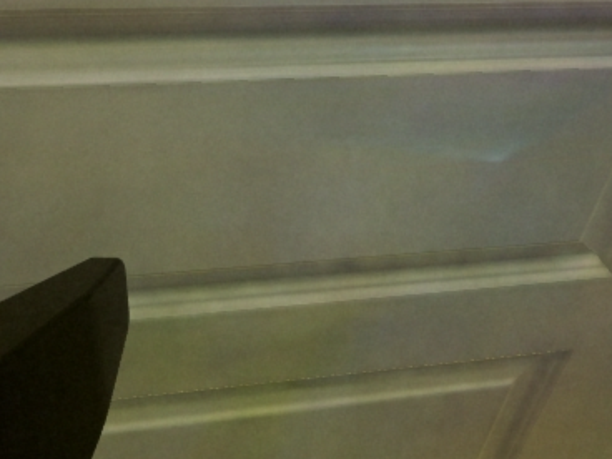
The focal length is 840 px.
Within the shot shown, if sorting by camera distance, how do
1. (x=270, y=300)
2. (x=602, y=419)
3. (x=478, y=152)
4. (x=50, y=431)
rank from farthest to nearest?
(x=602, y=419), (x=270, y=300), (x=478, y=152), (x=50, y=431)

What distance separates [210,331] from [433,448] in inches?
12.31

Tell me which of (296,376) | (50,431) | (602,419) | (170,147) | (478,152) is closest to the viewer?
(50,431)

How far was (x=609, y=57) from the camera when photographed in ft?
1.664

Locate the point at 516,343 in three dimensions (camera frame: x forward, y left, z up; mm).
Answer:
(714, -180, -97)

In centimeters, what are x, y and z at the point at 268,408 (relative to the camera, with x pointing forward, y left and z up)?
(71.8, 3.2, -15.2)

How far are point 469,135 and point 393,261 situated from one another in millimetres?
125

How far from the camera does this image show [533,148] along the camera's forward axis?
54.6cm

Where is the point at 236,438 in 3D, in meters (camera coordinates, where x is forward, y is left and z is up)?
(0.740, 0.060, -0.183)

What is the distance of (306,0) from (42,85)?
0.481 ft

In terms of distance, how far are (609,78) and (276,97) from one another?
0.689ft

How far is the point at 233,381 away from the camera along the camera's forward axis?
67.5 centimetres

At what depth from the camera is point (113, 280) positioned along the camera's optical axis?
10.4cm

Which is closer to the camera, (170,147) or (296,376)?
(170,147)

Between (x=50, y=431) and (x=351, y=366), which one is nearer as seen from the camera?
(x=50, y=431)

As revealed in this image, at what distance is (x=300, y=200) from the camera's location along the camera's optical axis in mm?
539

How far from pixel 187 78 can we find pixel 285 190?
0.107 m

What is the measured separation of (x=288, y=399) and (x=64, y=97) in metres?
0.364

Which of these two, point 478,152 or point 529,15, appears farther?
point 478,152

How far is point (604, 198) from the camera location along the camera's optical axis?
0.603m

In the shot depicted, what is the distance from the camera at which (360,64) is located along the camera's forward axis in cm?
47.6

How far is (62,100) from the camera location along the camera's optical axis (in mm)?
451

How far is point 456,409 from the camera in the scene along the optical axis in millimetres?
778
